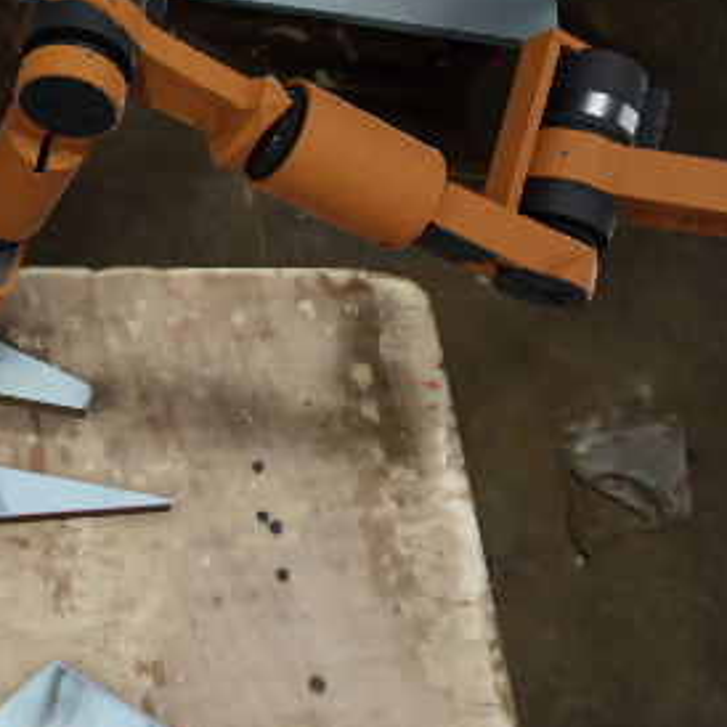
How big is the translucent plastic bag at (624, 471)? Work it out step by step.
True span: about 17.6 cm
Edges: (614, 419), (637, 530)
Span in the image = sqrt((637 - 614)^2 + (530 - 419)^2) = 113 px
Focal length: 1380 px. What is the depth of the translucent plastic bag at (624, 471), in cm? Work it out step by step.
Depth = focal length * true span / span in the image = 1380 * 17.6 / 113 = 214.9 cm
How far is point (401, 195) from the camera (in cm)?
71.6
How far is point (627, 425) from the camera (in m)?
2.131
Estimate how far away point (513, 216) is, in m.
0.756
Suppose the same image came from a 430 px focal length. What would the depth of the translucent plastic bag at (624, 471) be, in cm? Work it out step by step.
Depth = focal length * true span / span in the image = 430 * 17.6 / 113 = 67.0 cm
